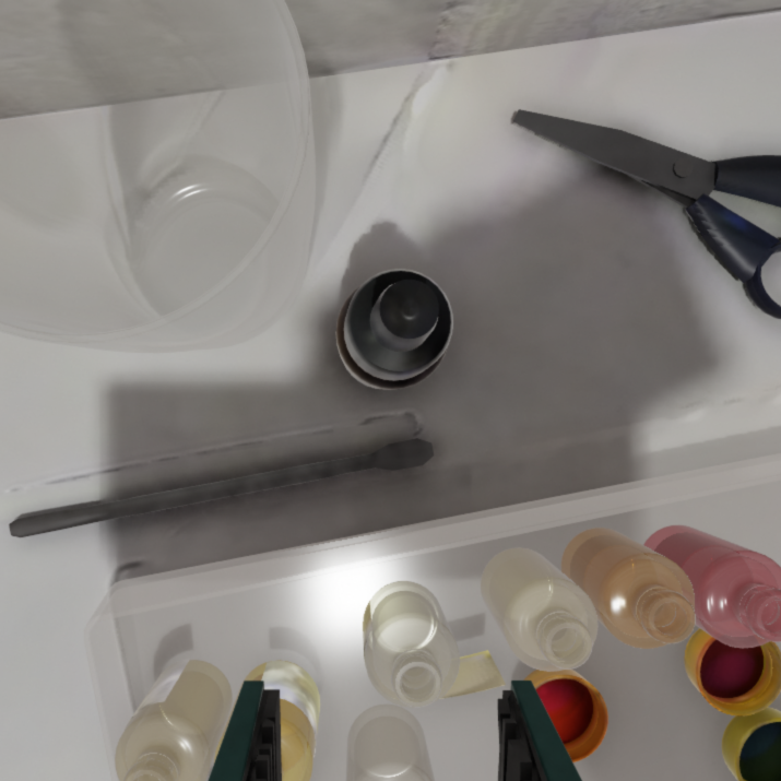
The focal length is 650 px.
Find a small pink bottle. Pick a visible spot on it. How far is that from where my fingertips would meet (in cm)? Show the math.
Where the fingertips would meet: at (387, 735), depth ≈ 13.2 cm
Small pink bottle: at (746, 598), depth ≈ 16.0 cm
Ahead = object depth − fingertip depth = 16.0 − 13.2 = 2.8 cm
Right of the fingertips ≈ 9.0 cm
Down from the fingertips ≈ -1.9 cm
Total distance = √(ahead² + right² + down²) = √(2.8² + 9.0² + (-1.9)²) = 9.6 cm
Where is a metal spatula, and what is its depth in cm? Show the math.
Pixel: (320, 471)
Opposite edges: (11, 534), (432, 449)
Size in the image = √((432 − 11)² + (534 − 449)²) = 429 px
Actual size ≈ 13.4 cm
Depth = focal length × actual size / size in the image = 650 × 13.4 / 429 = 20.3 cm
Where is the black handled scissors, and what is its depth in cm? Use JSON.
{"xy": [747, 245], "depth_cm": 19.9}
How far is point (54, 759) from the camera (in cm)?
20.6
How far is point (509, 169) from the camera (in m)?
0.20
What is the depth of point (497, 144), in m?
0.20
